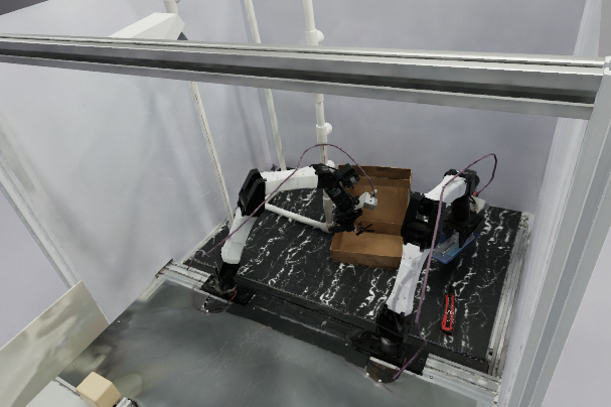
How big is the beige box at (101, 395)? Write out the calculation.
Physical span ~ 11.3 cm
Opposite edges: (85, 378), (112, 406)
Span in pixels = sqrt((112 - 85)**2 + (406 - 378)**2) = 39 px
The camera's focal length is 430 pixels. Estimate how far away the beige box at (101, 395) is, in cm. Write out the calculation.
Distance from the camera = focal length * physical span / span in pixels = 430 * 11.3 / 39 = 124.6 cm
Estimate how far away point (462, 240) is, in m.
1.403
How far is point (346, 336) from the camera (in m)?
1.345
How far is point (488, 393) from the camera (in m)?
1.148
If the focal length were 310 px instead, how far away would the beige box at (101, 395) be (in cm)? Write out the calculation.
Distance from the camera = focal length * physical span / span in pixels = 310 * 11.3 / 39 = 89.8 cm
